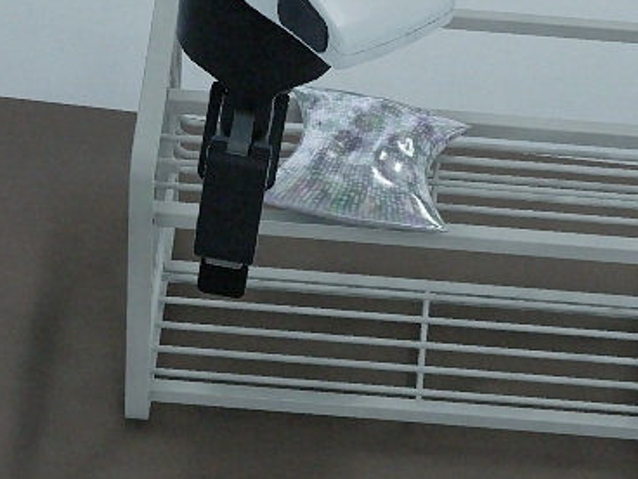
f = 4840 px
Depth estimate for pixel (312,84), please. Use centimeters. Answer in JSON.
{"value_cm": 283}
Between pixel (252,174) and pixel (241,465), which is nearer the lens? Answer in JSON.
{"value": "pixel (252,174)"}
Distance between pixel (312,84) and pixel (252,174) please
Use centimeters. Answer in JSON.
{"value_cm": 73}
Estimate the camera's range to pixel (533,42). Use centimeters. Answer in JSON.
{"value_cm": 287}
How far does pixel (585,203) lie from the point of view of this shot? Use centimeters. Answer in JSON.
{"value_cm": 263}
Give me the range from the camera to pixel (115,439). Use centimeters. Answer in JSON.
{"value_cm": 259}
